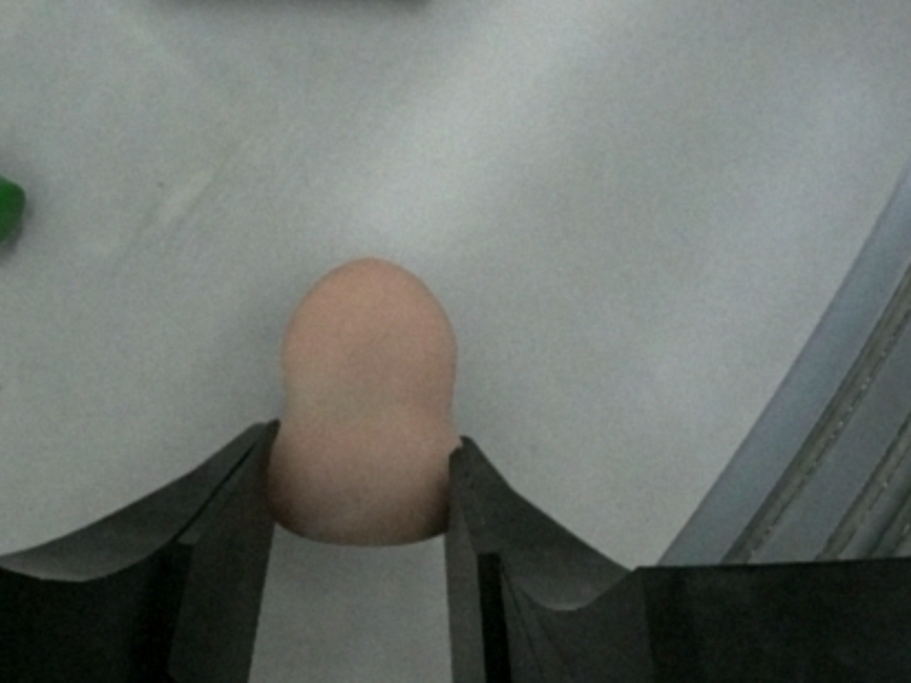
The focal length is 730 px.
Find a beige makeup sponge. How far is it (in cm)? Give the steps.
Pixel: (354, 425)
Edge pixels: (355, 545), (386, 261)
Span in the image = √((386 - 355)² + (545 - 261)²) = 286 px
Physical span ≈ 5.2 cm
Depth = focal length · physical span / span in the image = 730 · 5.2 / 286 = 13.3 cm
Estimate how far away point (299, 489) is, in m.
0.126
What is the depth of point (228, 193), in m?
0.178
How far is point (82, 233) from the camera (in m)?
0.180
